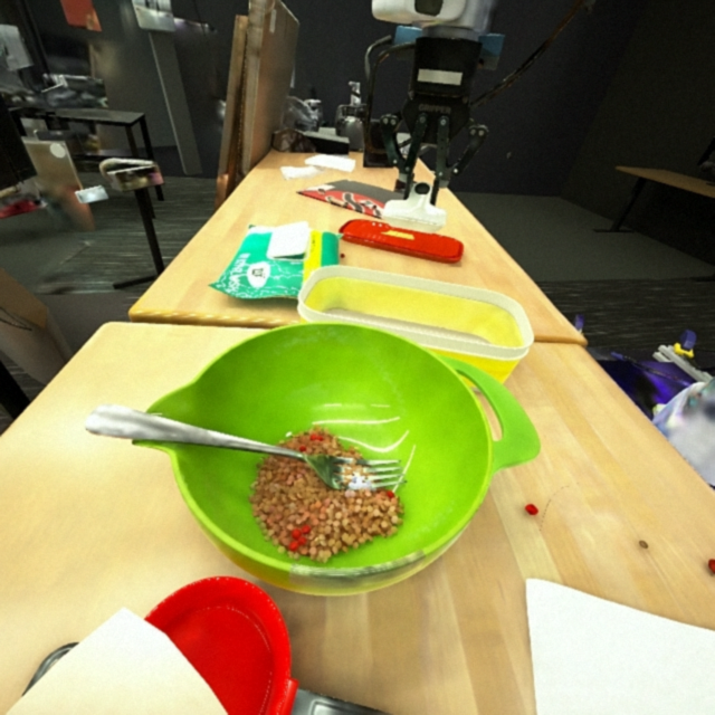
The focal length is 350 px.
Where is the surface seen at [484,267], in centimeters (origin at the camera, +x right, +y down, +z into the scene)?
(23.1, -16.4, 62.8)

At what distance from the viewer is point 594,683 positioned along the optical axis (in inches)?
7.52

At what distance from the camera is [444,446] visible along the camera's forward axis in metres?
0.26

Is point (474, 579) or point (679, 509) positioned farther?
point (679, 509)

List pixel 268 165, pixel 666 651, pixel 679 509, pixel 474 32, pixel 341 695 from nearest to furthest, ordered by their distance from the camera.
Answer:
pixel 341 695
pixel 666 651
pixel 679 509
pixel 474 32
pixel 268 165

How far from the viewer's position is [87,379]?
0.33m

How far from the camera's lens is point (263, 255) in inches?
18.31

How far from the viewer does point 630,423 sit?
0.35 metres

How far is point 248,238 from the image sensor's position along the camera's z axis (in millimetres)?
509

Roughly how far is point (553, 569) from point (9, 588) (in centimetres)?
33.6

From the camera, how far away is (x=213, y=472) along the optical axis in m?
0.22

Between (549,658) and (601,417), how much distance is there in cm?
24.1

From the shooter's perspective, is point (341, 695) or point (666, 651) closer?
point (341, 695)

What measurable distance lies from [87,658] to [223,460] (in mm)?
223

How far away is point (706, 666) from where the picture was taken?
202mm

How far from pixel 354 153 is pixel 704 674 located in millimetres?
1570

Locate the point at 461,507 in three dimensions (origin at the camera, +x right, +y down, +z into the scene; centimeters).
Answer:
(6.1, 8.7, 20.0)

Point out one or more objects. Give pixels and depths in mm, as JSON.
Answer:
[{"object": "red food tub lid", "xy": [437, 246], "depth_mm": 649}, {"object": "steel fork", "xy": [152, 430], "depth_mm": 195}, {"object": "green bowl", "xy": [332, 368], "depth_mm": 301}, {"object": "small brown granules", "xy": [316, 522], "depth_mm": 225}, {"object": "green wipes package", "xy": [274, 266], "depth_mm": 450}]
